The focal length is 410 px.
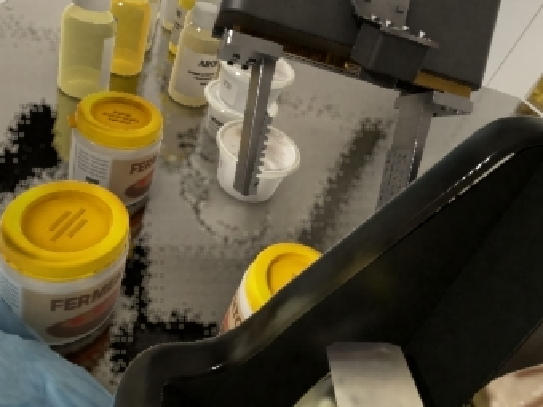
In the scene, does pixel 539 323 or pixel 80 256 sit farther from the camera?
pixel 80 256

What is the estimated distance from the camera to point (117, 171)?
264mm

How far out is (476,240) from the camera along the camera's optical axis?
0.149m

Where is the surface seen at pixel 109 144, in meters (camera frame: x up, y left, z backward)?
(0.039, 0.098, -0.250)

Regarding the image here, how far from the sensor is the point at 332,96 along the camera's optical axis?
55.0 centimetres

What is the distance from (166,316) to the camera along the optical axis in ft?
0.806

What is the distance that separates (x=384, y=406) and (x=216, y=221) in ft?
0.633

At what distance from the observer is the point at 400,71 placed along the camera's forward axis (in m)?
0.163

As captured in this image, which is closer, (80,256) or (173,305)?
(80,256)

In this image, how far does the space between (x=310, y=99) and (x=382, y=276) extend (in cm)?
40.3

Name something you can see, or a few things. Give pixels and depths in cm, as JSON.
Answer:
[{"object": "pale yellow bottle", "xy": [80, 48], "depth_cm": 32.8}, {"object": "jar", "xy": [90, 305], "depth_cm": 20.3}]

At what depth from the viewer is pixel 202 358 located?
167mm

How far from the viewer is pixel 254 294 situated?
0.201 metres

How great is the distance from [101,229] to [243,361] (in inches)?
3.66

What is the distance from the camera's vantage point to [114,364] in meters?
0.219

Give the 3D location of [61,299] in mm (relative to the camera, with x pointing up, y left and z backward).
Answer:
(-39, 91, -189)

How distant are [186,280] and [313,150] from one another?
0.217m
